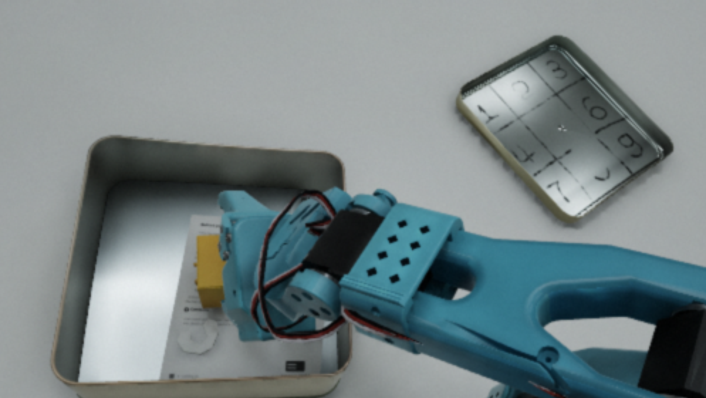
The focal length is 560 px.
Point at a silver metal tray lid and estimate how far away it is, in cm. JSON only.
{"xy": [544, 97], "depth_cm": 58.1}
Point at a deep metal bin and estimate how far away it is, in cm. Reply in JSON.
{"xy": [98, 290], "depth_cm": 39.1}
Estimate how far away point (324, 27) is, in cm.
54.9
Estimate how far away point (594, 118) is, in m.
0.586
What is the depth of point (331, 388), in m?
0.399
